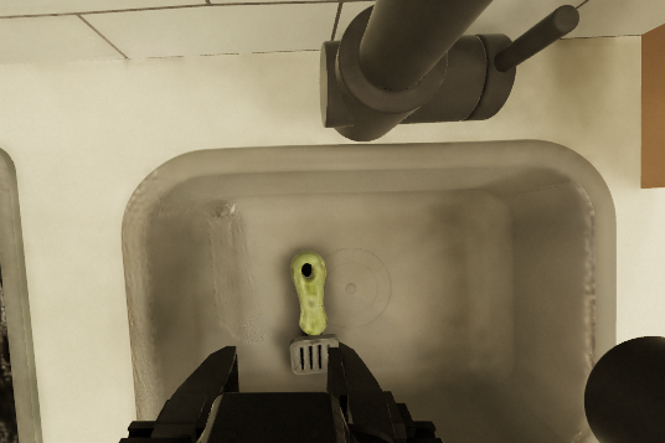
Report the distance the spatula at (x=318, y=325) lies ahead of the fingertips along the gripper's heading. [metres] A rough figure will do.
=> Estimated 0.06 metres.
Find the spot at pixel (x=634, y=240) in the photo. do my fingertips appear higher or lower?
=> In the photo, the fingertips appear lower than the spot at pixel (x=634, y=240).
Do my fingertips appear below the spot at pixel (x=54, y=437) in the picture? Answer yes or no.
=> No.
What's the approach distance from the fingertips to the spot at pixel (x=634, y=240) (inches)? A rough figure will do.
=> Still 1 inch.
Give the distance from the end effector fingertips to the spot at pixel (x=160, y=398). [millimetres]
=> roughly 71 millimetres
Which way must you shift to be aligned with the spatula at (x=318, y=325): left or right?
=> Right, no doubt.
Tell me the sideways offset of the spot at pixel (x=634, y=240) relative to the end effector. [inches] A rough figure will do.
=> Something like 7 inches to the right.
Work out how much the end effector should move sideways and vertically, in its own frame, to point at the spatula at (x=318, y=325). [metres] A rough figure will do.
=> It's 0.02 metres to the right and 0.02 metres down in the gripper's frame.
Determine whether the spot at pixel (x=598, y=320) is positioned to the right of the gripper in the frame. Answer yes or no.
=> yes
